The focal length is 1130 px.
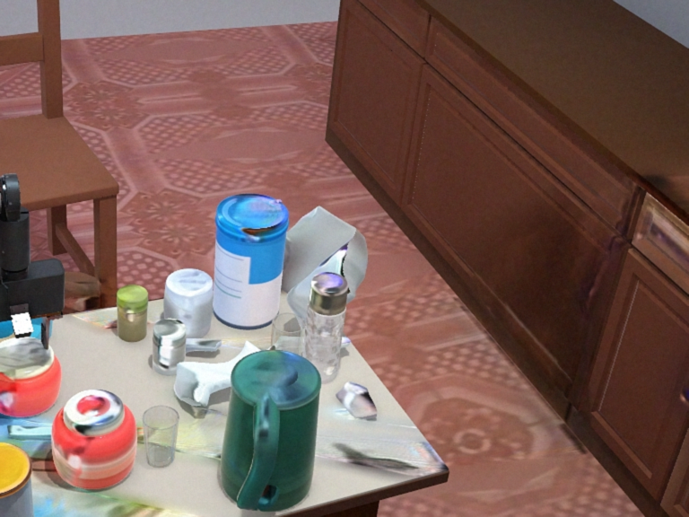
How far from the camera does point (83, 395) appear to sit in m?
1.738

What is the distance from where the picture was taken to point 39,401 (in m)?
1.842

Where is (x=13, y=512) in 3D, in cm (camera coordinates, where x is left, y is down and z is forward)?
(45.3, 34.7, 153.7)

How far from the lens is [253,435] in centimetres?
159.9

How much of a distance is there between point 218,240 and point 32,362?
40.5 centimetres

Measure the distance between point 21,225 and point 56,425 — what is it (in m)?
0.314

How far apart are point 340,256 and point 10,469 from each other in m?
0.725

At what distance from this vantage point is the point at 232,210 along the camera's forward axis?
6.716ft

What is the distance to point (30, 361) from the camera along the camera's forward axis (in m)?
1.833

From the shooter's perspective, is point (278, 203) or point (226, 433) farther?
point (278, 203)

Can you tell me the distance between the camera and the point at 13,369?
1.815 m

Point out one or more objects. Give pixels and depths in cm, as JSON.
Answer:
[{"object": "green pitcher", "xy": [268, 469], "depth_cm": 161.2}, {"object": "red canister", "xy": [48, 389], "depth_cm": 184.4}, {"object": "glass", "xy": [154, 420], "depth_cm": 179.5}, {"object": "large blue white container", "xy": [253, 308], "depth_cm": 209.1}, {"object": "red jar", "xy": [103, 460], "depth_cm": 170.3}]

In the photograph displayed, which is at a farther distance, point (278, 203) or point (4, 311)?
point (278, 203)

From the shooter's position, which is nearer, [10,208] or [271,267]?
[10,208]

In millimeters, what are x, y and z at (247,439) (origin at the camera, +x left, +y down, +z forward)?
(144, 268, 1670)

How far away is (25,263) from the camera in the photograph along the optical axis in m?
1.685

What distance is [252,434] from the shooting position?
5.448 feet

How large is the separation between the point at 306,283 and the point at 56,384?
1.582 ft
